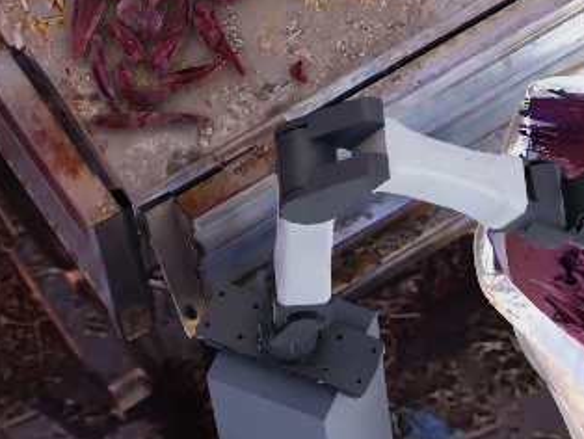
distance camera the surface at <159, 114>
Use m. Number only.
4.54

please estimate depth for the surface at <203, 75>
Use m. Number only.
4.54

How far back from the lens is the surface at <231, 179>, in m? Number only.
4.52

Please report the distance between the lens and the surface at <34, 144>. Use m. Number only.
4.56

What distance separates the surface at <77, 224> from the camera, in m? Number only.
4.73

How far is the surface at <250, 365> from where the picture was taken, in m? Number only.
4.40

